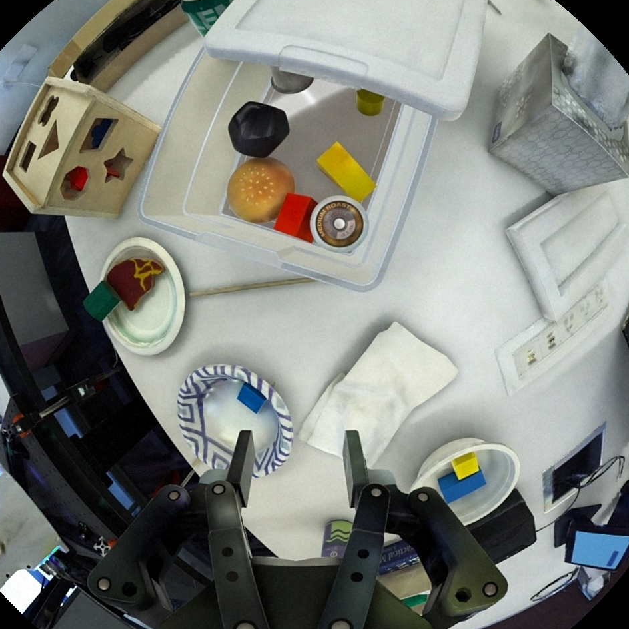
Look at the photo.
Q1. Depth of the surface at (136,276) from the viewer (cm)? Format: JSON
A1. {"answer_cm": 29.7}

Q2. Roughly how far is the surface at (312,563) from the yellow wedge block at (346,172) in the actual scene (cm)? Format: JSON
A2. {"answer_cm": 29.0}

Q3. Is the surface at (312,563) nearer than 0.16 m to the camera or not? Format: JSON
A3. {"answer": true}

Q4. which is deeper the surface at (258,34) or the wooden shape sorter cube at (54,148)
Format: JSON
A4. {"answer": "wooden shape sorter cube at (54,148)"}

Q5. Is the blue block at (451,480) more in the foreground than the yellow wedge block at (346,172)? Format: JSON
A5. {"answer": false}

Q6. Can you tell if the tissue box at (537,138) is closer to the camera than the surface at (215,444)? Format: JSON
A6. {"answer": true}

